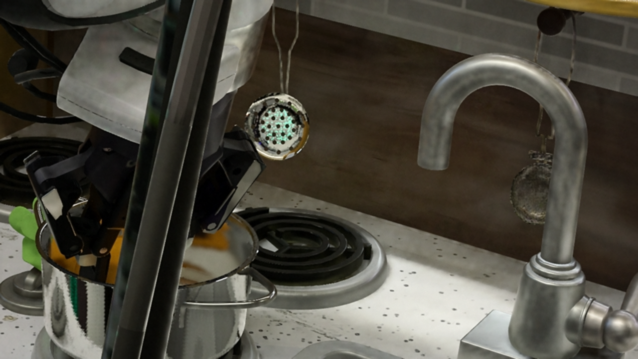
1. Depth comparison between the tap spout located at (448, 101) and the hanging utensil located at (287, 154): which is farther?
hanging utensil
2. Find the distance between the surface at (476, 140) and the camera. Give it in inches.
48.5
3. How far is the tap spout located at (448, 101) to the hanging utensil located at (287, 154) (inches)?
8.0
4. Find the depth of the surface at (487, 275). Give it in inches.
48.0
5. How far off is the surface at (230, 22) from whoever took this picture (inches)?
35.5
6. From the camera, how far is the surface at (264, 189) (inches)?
52.1
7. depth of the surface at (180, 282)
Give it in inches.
44.1
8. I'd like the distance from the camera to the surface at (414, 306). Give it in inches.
46.1
